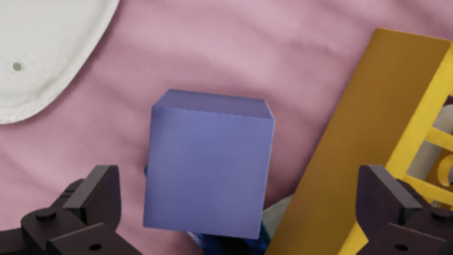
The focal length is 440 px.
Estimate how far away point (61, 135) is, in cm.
31.4
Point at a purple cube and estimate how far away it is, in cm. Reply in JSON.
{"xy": [232, 157], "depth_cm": 24.0}
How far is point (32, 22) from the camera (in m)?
0.28
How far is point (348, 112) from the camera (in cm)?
27.9
